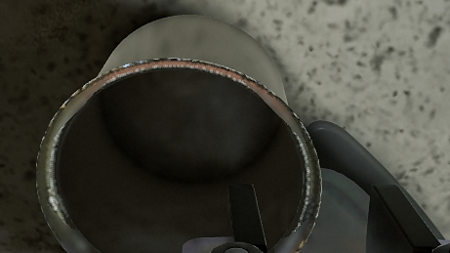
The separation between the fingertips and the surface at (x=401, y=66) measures 14 cm.
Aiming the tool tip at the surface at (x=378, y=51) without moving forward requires 5 cm right and 2 cm up.
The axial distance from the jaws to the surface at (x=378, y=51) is 12 cm.
